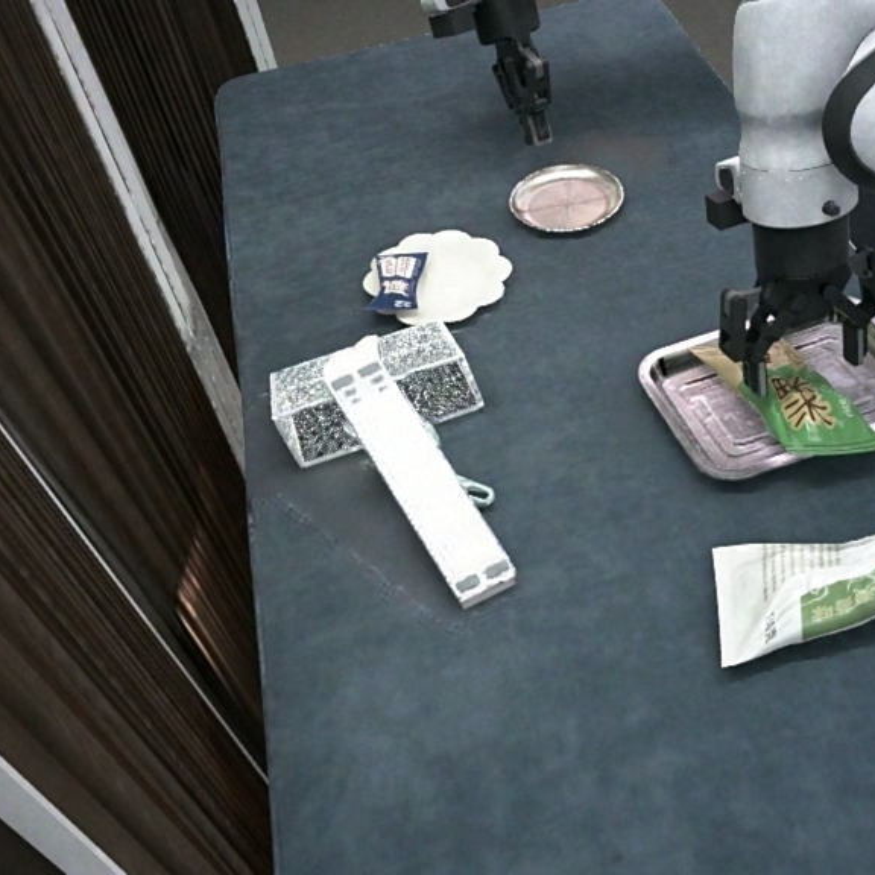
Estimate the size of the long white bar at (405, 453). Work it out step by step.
Physical size ≈ 26.6 cm
Opposite edges: (344, 350), (490, 595)
Apparent size = √((490 - 344)² + (595 - 350)²) = 285 px
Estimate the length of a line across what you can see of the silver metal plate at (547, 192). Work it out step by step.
Physical size ≈ 13.4 cm
Opposite edges: (510, 198), (622, 198)
Apparent size = 622 - 510 = 112 px
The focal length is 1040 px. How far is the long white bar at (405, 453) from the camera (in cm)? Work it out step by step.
Distance = focal length × physical size / apparent size = 1040 × 26.6 / 285 = 97.1 cm
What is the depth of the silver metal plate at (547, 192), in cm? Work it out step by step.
Distance = focal length × physical size / apparent size = 1040 × 13.4 / 112 = 124.4 cm
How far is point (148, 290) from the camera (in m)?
1.16
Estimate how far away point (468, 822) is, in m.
0.75
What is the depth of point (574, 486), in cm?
95.1
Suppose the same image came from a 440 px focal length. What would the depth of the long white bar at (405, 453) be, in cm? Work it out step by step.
Distance = focal length × physical size / apparent size = 440 × 26.6 / 285 = 41.1 cm
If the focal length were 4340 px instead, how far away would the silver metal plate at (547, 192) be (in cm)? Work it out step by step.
Distance = focal length × physical size / apparent size = 4340 × 13.4 / 112 = 519.2 cm
